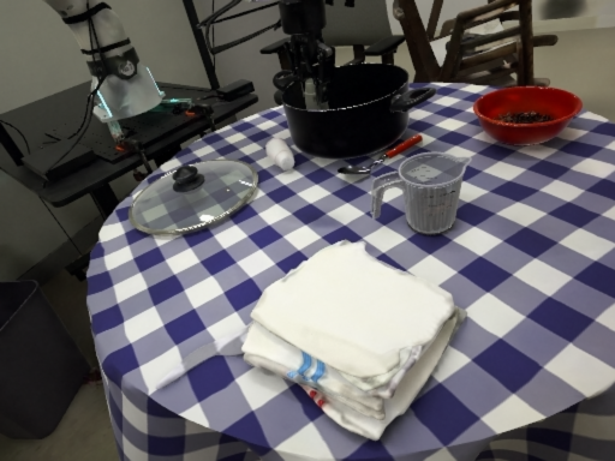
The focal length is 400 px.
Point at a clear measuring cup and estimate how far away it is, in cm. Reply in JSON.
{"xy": [431, 215], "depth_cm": 51.7}
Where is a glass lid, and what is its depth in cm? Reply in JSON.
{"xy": [168, 207], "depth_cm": 68.3}
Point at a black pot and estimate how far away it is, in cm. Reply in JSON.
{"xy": [370, 119], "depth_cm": 68.6}
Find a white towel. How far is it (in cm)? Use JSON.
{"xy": [372, 298], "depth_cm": 41.7}
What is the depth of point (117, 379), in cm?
46.4
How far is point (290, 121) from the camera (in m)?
0.76
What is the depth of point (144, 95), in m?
1.01
